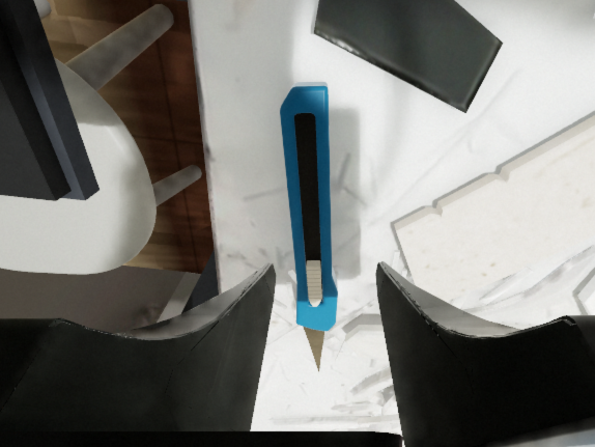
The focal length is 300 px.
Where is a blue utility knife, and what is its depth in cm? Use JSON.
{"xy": [312, 278], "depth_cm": 17.2}
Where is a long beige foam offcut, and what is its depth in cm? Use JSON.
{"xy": [453, 235], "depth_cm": 16.3}
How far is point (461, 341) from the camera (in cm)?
6.0
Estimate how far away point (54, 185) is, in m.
0.141
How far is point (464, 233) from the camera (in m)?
0.162
